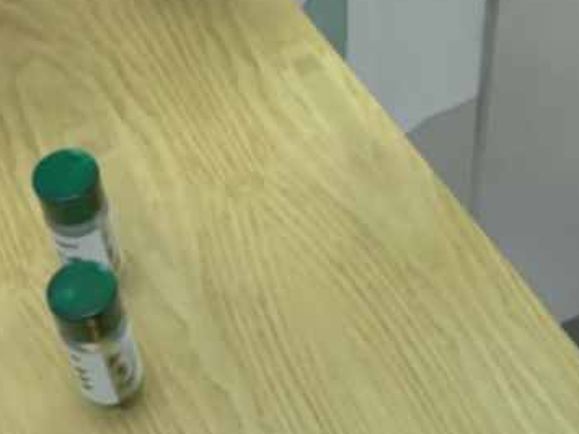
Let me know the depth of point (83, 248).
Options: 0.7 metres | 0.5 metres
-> 0.7 metres
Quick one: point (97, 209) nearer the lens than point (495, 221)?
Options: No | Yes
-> Yes
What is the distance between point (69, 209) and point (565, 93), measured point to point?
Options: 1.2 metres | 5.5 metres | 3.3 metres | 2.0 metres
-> 1.2 metres
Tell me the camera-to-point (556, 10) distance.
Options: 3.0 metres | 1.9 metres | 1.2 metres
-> 1.9 metres
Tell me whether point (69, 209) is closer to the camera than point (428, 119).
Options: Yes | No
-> Yes
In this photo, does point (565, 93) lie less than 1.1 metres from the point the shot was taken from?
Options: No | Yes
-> No
